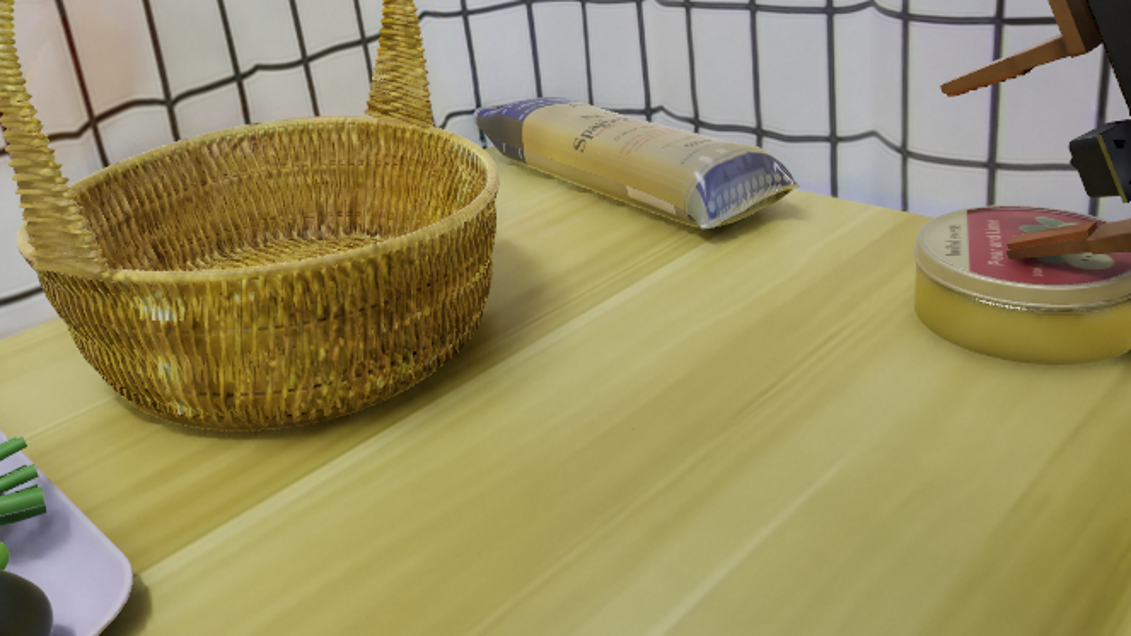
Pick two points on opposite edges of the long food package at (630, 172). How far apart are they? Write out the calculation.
True size ~ 5.9 cm
Opposite edges: (623, 201), (644, 121)
Size in pixels = sqrt((644 - 623)**2 + (201 - 121)**2) = 83 px
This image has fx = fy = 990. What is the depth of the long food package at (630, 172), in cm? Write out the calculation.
Depth = focal length * true size / size in pixels = 990 * 5.9 / 83 = 70.4 cm
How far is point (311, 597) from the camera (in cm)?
35.4
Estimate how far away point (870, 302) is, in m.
0.51
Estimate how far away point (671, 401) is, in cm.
44.6
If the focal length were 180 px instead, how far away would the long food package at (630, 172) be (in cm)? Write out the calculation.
Depth = focal length * true size / size in pixels = 180 * 5.9 / 83 = 12.8 cm
